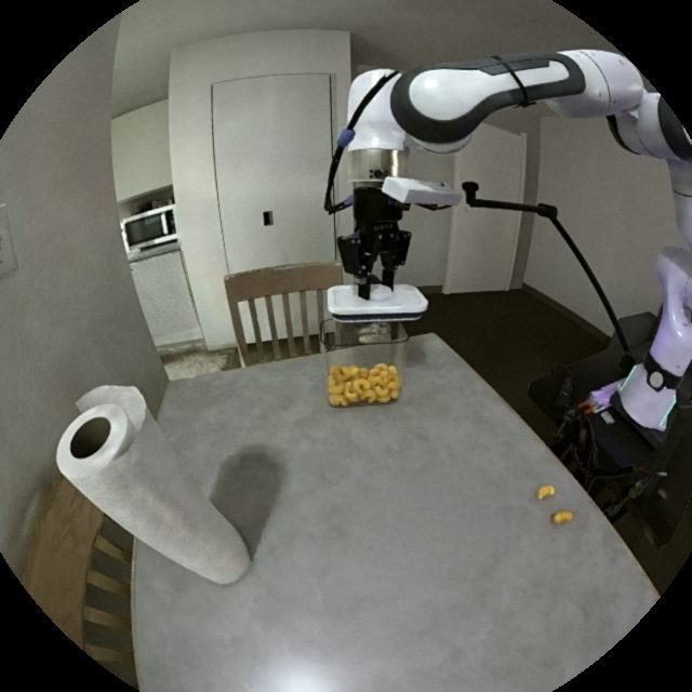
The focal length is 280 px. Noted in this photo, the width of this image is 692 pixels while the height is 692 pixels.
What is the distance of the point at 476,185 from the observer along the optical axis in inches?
19.66

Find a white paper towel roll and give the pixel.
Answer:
(131,458)

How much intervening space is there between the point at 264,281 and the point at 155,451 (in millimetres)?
848

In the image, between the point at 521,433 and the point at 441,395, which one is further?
the point at 441,395

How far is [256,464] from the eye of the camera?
0.43m

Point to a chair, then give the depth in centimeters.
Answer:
(267, 277), 93.0 centimeters

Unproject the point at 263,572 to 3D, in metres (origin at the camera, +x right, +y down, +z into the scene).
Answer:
(-0.110, 0.302, 0.271)

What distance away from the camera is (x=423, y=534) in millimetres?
319

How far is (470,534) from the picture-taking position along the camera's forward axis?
308 millimetres

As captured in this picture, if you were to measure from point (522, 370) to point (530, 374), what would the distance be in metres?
0.07

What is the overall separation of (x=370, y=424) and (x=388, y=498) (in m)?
0.16

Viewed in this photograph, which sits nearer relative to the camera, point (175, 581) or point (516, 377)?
point (175, 581)

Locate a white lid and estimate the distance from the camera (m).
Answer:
(402, 296), 0.449 m

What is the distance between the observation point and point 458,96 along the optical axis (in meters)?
0.17

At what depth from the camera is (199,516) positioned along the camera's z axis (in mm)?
195

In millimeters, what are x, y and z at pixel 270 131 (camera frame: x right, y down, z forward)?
(-489, -1396, 1382)

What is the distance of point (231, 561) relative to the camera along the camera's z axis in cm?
23.9

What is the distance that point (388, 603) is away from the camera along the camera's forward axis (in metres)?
0.24

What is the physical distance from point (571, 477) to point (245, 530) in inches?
22.05

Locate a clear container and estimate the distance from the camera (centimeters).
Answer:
[380,348], 46.7 centimeters

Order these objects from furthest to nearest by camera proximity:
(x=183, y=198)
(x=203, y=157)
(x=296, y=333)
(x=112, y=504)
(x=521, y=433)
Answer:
(x=296, y=333) → (x=183, y=198) → (x=203, y=157) → (x=521, y=433) → (x=112, y=504)
